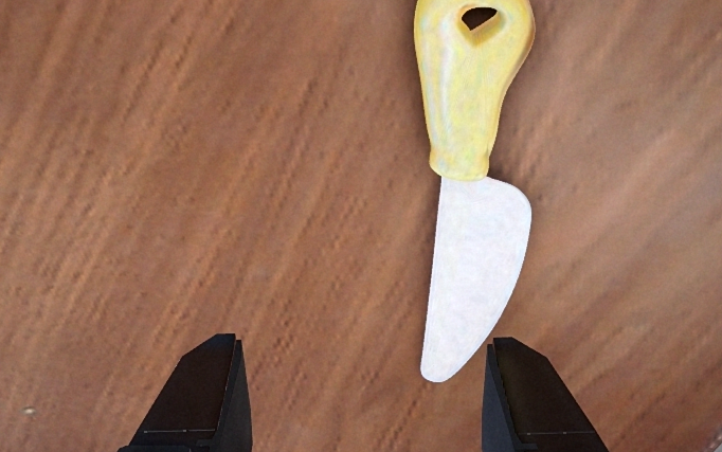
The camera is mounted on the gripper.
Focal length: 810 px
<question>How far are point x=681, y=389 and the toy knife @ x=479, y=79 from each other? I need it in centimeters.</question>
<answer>It's about 13.0 cm.</answer>
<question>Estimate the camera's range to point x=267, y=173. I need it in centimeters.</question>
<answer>Its depth is about 21.9 cm.</answer>
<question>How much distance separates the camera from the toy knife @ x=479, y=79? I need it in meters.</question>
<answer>I'd say 0.194 m.</answer>
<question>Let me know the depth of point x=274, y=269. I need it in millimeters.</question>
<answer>234 mm or so.</answer>
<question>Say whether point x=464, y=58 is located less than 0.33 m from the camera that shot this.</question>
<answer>Yes</answer>
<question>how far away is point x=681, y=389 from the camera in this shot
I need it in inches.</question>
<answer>Maybe 10.1 in.</answer>
